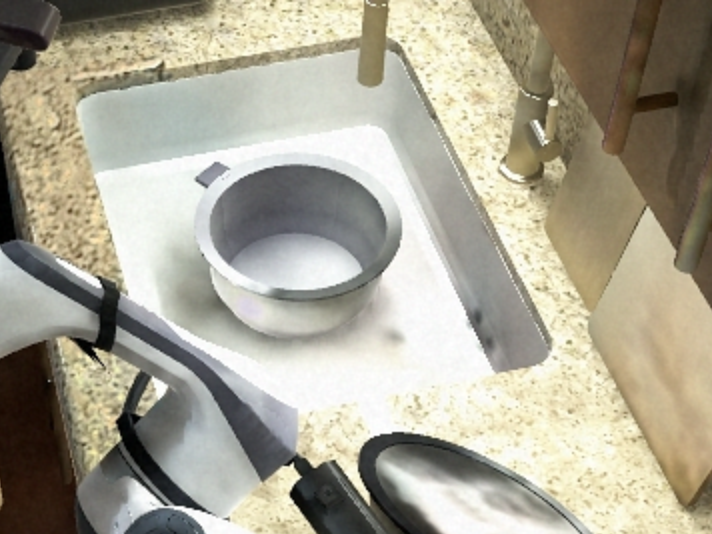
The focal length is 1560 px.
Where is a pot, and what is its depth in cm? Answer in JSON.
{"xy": [261, 225], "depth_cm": 188.2}
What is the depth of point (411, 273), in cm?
185.4
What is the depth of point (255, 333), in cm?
179.7
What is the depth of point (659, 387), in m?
1.472
